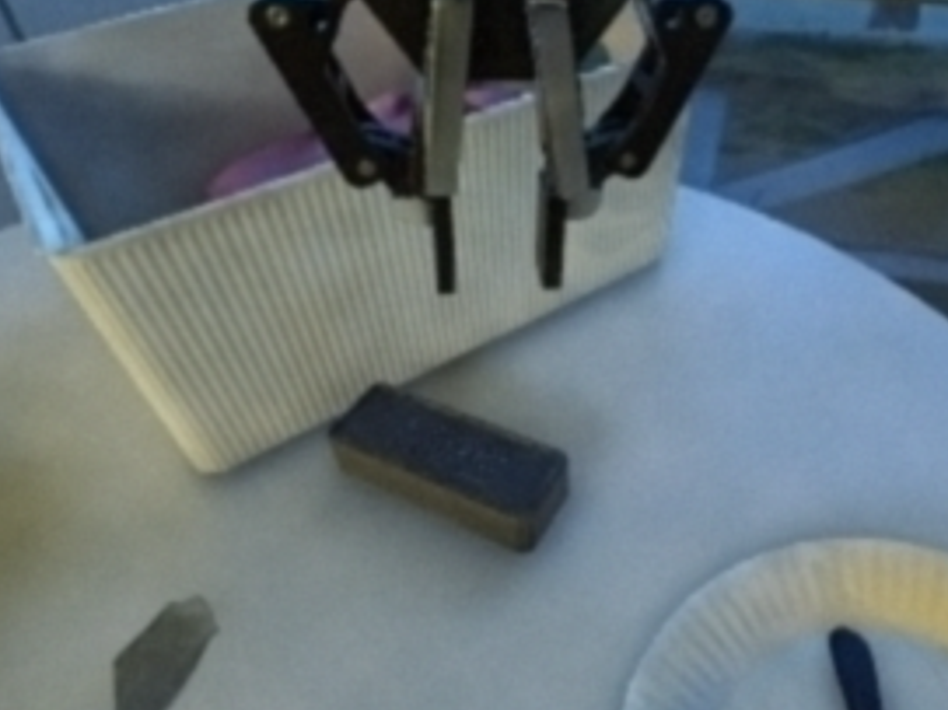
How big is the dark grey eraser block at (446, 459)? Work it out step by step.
Physical size ≈ 13.0 cm
Endpoints: (343, 414), (559, 510)
Size in the image = √((559 − 343)² + (510 − 414)²) = 236 px
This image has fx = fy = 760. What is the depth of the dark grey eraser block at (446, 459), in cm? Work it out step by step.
Depth = focal length × physical size ÷ size in the image = 760 × 13.0 ÷ 236 = 41.9 cm
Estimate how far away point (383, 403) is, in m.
0.42
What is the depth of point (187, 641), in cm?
35.6
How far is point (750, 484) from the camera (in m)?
0.41
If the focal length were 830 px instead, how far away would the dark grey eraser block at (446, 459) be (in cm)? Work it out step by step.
Depth = focal length × physical size ÷ size in the image = 830 × 13.0 ÷ 236 = 45.7 cm
